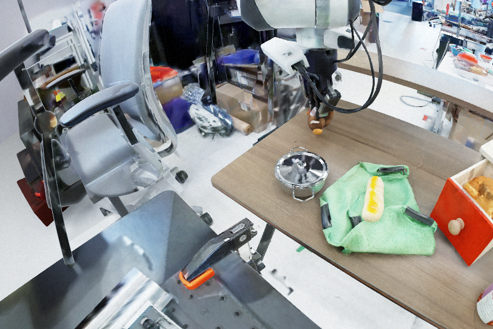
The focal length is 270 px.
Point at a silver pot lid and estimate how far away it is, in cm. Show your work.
Pixel: (302, 169)
Edge pixels: (274, 169), (327, 169)
Apparent span = 327 - 274 = 53 px
Actual span ≈ 9.7 cm
Distance from the camera = focal length * actual span / apparent span = 270 * 9.7 / 53 = 49.4 cm
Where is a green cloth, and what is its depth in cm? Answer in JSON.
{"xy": [358, 234], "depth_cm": 36.0}
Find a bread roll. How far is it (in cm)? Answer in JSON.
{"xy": [376, 198], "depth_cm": 38.6}
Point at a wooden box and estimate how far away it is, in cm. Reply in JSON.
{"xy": [471, 241], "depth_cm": 27.7}
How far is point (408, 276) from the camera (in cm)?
31.4
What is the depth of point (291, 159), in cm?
49.9
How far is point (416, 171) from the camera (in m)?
0.463
